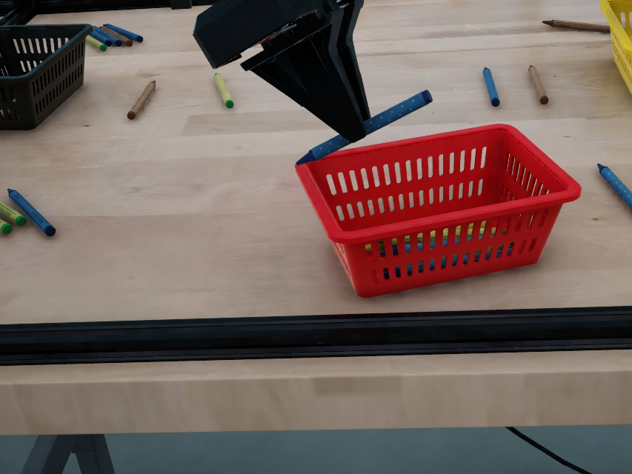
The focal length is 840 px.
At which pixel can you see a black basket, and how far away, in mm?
(59,78), 835 mm

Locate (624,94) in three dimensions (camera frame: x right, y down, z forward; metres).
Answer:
(0.285, -0.132, 0.769)

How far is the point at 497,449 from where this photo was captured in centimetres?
153.0

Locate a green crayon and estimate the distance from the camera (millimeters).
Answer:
(4, 225), 628 millimeters

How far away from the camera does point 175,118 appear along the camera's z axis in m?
0.800

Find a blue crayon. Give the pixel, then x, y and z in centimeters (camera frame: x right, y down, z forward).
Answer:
[400, 107], at (4.8, -7.3, 47.6)

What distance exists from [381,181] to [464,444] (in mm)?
1078

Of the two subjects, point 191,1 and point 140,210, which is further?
point 191,1

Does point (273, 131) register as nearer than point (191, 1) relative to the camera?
Yes

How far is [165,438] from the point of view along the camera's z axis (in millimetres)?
1627

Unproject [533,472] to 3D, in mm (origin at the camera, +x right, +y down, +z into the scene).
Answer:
(384, 416, 1477)

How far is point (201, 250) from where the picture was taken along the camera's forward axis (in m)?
0.591

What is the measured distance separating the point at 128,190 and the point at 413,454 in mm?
1017

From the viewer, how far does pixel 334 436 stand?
1.594m

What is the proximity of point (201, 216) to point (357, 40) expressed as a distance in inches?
16.10

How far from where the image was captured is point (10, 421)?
0.500m

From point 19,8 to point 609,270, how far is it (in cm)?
89.1

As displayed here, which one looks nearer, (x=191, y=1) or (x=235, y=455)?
(x=191, y=1)

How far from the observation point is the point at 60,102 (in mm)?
848

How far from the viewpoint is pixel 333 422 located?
0.484 metres

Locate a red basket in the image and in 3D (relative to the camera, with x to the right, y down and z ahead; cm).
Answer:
[367, 281], at (3.1, 2.7, 51.5)
